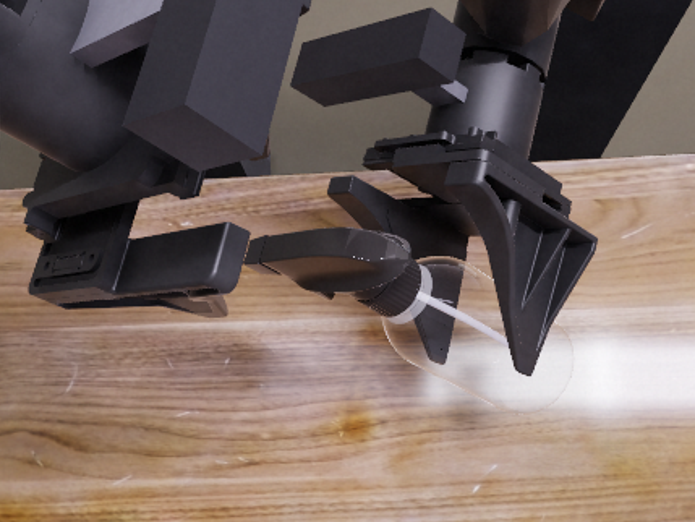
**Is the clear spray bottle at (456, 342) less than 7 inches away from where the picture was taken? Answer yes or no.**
No.

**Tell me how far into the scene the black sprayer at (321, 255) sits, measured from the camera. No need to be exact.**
16 inches.

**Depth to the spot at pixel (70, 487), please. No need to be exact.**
24 inches.

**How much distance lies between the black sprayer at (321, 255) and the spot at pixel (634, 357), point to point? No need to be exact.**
11 inches.

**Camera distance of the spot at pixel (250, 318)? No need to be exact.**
25 inches.

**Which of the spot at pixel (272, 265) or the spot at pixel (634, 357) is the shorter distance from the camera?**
The spot at pixel (272, 265).

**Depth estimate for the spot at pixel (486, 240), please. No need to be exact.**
18 inches.

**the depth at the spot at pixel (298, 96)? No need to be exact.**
64 inches.

